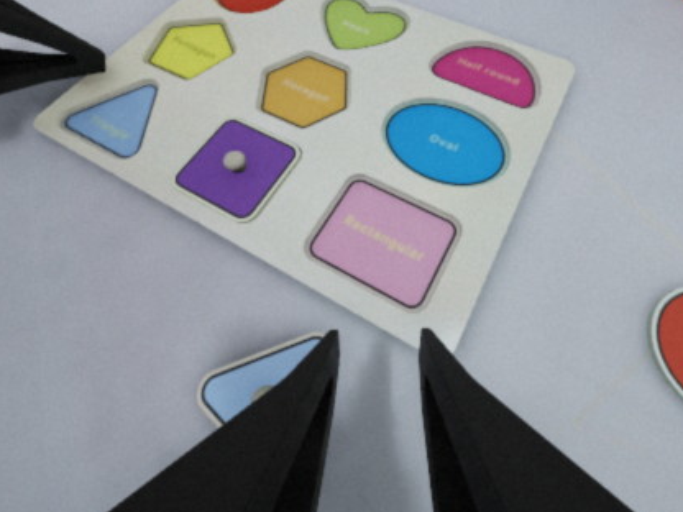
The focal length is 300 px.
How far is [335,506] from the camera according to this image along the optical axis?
0.143 metres

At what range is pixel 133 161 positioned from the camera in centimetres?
20.9

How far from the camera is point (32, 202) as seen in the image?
21.5 centimetres

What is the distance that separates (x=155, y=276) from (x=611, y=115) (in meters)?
0.310

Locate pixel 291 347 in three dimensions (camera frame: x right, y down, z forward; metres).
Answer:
(-0.021, 0.045, 0.163)

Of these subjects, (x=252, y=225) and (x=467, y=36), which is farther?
(x=467, y=36)

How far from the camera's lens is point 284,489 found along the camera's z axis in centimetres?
8.6

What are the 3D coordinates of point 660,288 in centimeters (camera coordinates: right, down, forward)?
(17.8, 1.7, 14.6)

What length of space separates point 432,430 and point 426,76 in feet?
0.712

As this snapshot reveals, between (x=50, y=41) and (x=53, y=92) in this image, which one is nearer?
(x=50, y=41)

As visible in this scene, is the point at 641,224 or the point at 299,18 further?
the point at 299,18

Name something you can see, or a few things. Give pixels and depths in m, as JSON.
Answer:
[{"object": "shape puzzle board", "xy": [370, 224], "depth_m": 0.178}]

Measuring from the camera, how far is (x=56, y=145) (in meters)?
0.228

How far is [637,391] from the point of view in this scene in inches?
5.33

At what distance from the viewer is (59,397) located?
6.89 inches

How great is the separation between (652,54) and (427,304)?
26.4cm

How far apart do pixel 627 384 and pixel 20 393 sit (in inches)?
11.79

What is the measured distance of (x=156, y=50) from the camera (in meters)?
0.245
